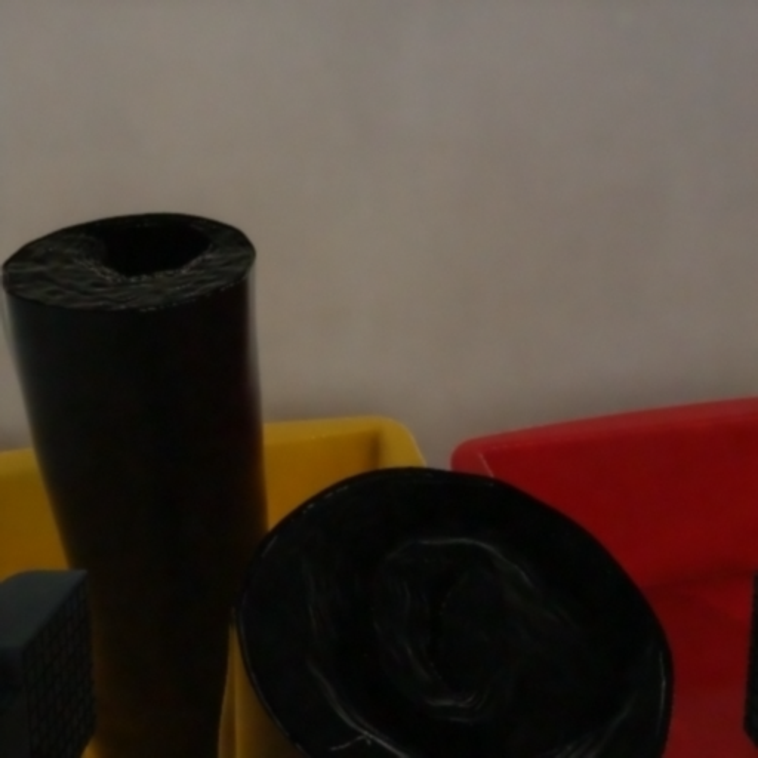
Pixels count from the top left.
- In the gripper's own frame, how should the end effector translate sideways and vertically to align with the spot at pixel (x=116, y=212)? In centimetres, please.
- It's 8.2 cm to the left and 4.8 cm up.
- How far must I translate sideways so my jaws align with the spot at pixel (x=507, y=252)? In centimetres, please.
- It comes to 3.8 cm to the right.
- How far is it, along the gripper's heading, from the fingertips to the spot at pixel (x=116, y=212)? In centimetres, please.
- Approximately 18.5 cm.
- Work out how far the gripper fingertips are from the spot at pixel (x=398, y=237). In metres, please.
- roughly 0.209 m
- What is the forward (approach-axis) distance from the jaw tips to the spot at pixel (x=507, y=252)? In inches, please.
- Looks like 8.5 in.
